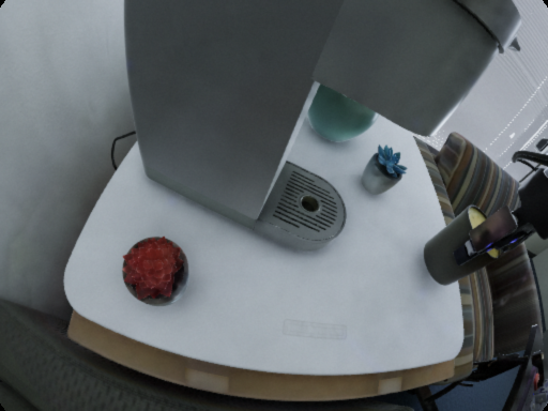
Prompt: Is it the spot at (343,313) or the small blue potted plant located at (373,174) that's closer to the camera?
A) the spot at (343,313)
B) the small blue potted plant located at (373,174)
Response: A) the spot at (343,313)

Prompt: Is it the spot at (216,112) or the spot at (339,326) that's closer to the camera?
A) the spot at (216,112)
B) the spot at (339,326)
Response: A) the spot at (216,112)

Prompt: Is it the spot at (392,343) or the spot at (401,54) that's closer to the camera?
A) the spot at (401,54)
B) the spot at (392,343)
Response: A) the spot at (401,54)

